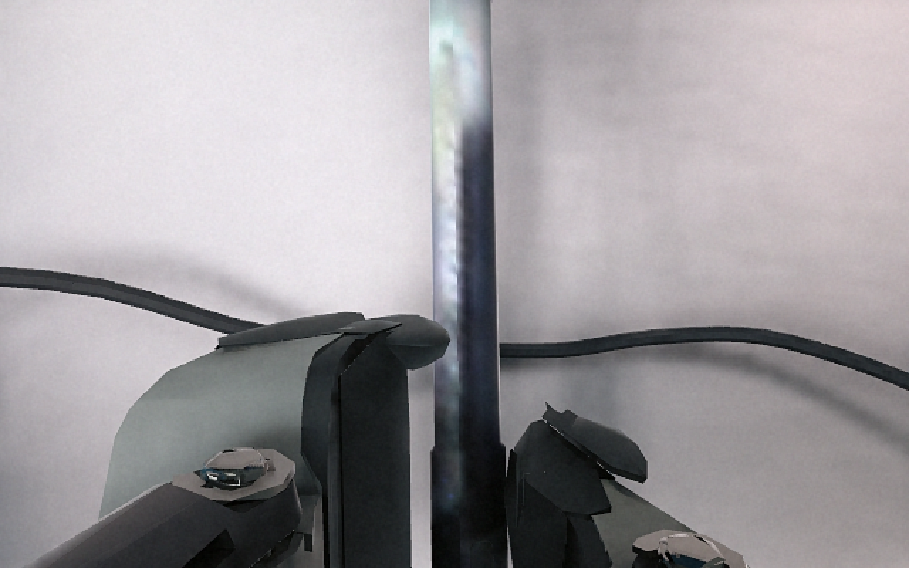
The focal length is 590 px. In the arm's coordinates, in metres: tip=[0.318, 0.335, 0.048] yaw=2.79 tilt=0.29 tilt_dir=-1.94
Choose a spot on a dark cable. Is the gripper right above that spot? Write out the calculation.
Dark cable: pixel (708, 337)
Where the gripper would land: (463, 437)
Offset right in the picture: about 0.058 m
Offset up in the picture: about 0.023 m
Picture right, in the arm's axes = (cos(yaw), sin(yaw)) = (cos(2.79), sin(2.79)) = (-0.939, 0.344)
Picture up, in the arm's axes = (-sin(yaw), cos(yaw)) = (-0.344, -0.939)
Move = offset right * picture right + offset up * picture up = 0.058 * (-0.939, 0.344) + 0.023 * (-0.344, -0.939) = (-0.062, -0.002) m
Goal = tip + move = (0.318, 0.335) + (-0.062, -0.002) = (0.256, 0.333) m
Distance to move = sqrt((-0.062)^2 + (-0.002)^2) = 0.062 m
Lined up (within 0.02 m)? 0.062 >= 0.02, so no
